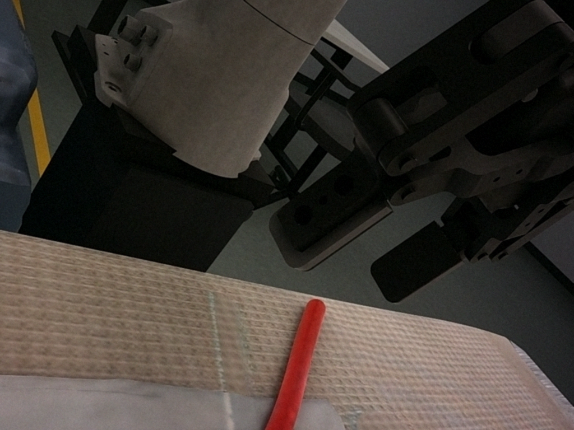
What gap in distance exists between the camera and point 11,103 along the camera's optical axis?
48.5 cm

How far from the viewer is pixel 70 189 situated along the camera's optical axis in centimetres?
58.5

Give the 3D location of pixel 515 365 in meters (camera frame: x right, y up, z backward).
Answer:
(0.263, -0.173, -0.707)

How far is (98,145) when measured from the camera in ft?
1.85

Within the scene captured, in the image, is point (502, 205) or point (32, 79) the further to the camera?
point (32, 79)

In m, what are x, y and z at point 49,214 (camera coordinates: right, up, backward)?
(-0.235, 0.001, -0.607)

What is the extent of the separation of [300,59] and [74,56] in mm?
236

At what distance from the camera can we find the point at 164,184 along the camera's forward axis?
53.8 centimetres

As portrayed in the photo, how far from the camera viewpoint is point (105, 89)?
1.745 ft

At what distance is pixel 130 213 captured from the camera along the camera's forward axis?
54.3 centimetres

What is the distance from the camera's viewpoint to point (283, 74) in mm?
539

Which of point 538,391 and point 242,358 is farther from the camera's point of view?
point 538,391

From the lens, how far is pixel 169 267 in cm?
42.7

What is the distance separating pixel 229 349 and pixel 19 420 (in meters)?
0.15

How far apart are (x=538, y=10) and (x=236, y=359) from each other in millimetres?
287

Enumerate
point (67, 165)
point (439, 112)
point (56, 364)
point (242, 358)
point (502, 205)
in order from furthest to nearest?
1. point (67, 165)
2. point (242, 358)
3. point (56, 364)
4. point (502, 205)
5. point (439, 112)

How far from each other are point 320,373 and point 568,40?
1.071 feet
